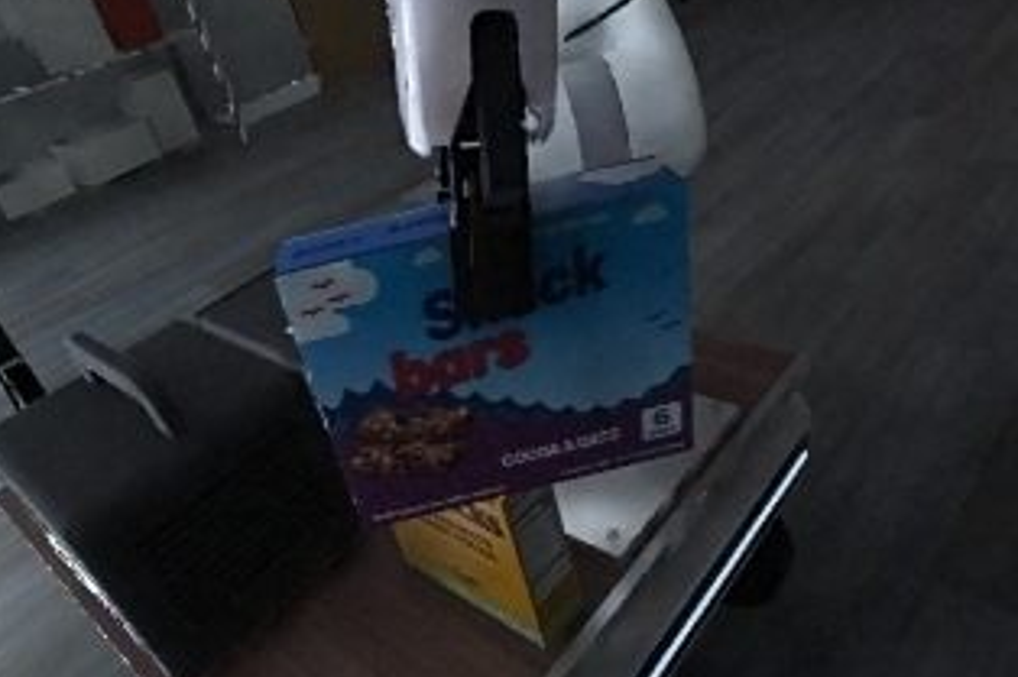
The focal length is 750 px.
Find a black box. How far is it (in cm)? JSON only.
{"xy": [189, 510], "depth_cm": 52.6}
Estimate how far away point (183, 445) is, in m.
0.522
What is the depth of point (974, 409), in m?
1.172
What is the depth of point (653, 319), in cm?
31.9
